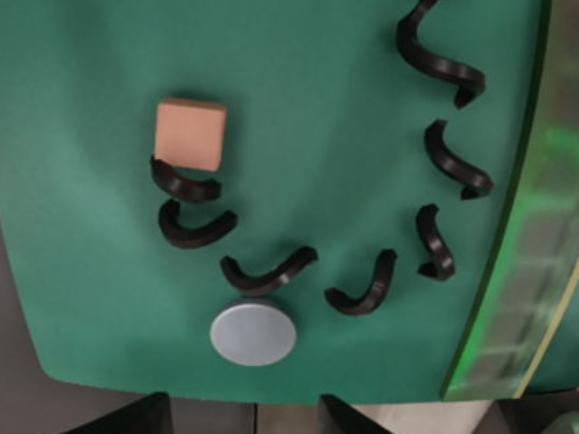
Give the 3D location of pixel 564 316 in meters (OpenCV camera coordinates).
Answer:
(0.079, 0.028, 0.109)

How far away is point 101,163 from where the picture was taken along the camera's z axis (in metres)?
0.083

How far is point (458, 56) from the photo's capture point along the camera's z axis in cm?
7.7

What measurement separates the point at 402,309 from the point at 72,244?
7.8 centimetres

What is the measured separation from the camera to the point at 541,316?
0.103 m

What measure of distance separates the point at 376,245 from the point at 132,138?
0.180 feet

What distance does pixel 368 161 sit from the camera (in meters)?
0.086

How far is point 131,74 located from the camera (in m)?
0.075

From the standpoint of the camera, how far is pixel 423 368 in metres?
0.114

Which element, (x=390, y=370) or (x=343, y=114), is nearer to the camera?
(x=343, y=114)

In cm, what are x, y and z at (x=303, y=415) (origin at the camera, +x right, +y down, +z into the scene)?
(4.5, 59.4, 124.7)

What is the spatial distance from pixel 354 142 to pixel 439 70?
0.022 meters

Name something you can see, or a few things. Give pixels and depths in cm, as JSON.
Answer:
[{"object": "coin battery", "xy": [273, 339], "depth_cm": 10.1}]

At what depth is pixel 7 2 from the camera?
0.218 ft

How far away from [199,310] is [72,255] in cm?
3.2

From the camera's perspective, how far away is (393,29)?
0.243 ft

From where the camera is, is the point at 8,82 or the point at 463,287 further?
the point at 463,287
